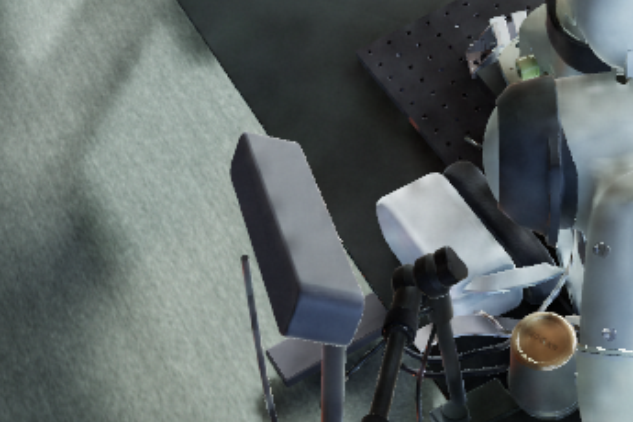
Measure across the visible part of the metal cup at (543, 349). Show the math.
Real size ≈ 9.5 cm
Opposite edges: (543, 311), (543, 420)
Apparent size = 420 − 311 = 109 px
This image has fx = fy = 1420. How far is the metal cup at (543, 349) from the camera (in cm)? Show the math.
Depth = focal length × real size ÷ apparent size = 1420 × 9.5 ÷ 109 = 123.8 cm
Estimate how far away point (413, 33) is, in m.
1.61
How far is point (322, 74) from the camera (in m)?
1.61
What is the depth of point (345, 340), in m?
0.67
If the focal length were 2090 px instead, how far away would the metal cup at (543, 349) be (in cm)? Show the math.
Depth = focal length × real size ÷ apparent size = 2090 × 9.5 ÷ 109 = 182.2 cm
